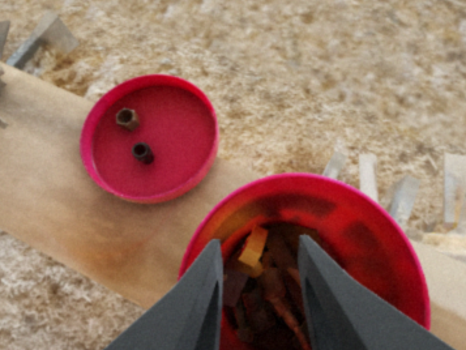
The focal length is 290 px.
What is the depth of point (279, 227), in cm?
22.5
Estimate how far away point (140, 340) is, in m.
0.056
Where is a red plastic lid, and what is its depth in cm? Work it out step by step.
Pixel: (169, 112)
Edge pixels: (79, 139), (219, 139)
Size in the image = 219 - 79 = 140 px
Actual size: about 12.2 cm
Distance = focal length * actual size / size in the image = 290 * 12.2 / 140 = 25.3 cm
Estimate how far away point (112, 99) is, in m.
0.274
